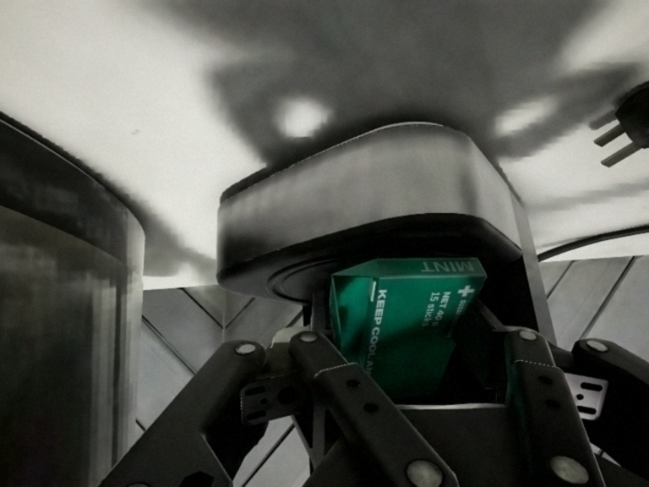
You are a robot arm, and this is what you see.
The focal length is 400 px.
Could you check if the surface at (436,345) is closer to the camera than 8 cm? Answer yes or no.
=> No.
Could you check if the surface at (471,256) is closer to the camera than 9 cm? Answer yes or no.
=> No.
Could you check if the surface at (509,198) is closer to the camera than 40 cm? Answer yes or no.
=> Yes.
Could you check if the surface at (84,358) is closer to the camera than 40 cm? Answer yes or no.
=> Yes.
Could you check if the surface at (198,341) is closer to the camera than 80 cm? Answer yes or no.
=> Yes.
